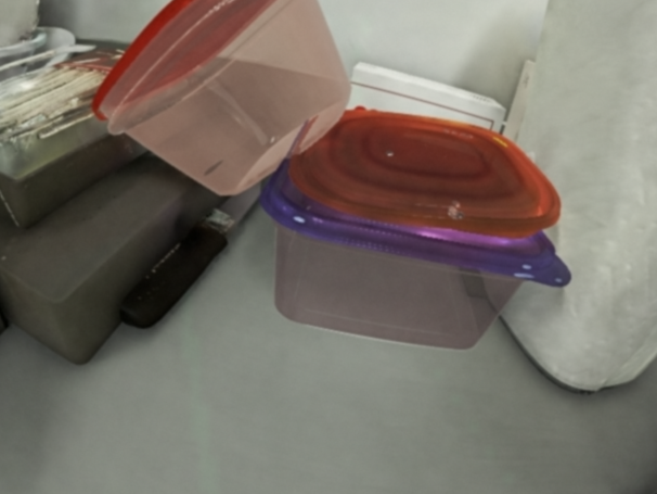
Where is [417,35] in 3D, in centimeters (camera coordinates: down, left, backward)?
(-20.0, -8.6, -32.0)

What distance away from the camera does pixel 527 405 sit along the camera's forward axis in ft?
0.628

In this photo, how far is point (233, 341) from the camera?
0.660ft

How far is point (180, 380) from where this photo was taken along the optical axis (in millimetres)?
173

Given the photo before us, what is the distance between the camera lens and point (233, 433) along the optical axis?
157mm

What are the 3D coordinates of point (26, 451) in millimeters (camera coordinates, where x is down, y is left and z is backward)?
(94, 129, -116)

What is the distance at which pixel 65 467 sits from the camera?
0.118 metres

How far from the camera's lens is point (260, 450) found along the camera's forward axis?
153 mm

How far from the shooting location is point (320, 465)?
0.500ft

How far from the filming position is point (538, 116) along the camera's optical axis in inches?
8.63

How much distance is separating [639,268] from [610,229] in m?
0.026

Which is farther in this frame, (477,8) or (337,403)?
(477,8)

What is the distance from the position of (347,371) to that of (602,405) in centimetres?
16.8

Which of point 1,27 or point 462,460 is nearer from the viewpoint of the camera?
point 462,460

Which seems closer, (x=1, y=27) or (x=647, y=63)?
(x=647, y=63)

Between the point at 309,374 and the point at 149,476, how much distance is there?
96 millimetres

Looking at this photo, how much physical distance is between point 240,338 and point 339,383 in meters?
0.059
